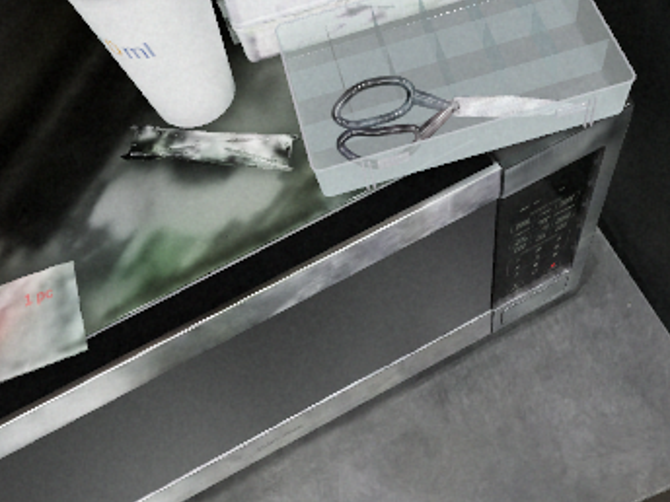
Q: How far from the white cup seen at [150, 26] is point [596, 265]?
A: about 51.8 cm
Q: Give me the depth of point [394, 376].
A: about 67.6 cm
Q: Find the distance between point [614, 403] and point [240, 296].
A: about 41.4 cm
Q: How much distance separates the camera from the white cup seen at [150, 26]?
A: about 41.5 cm
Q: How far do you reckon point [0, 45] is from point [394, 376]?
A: about 42.8 cm
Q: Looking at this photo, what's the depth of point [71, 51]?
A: about 56.2 cm
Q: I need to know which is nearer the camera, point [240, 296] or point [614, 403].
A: point [240, 296]
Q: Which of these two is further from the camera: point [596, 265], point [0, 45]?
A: point [596, 265]
